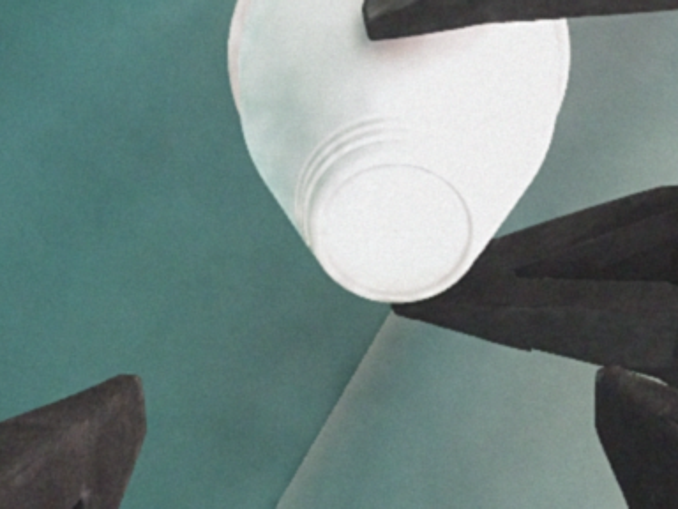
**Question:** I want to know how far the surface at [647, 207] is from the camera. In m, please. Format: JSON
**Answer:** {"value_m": 0.243}

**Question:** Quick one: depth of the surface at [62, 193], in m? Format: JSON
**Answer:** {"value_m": 0.379}

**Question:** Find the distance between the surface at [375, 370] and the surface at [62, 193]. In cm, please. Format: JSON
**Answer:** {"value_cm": 12.8}

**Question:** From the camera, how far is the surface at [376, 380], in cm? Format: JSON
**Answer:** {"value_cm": 36.5}

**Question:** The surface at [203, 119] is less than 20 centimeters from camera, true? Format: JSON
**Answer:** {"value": false}

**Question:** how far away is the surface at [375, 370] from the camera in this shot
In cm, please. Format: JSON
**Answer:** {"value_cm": 36.7}

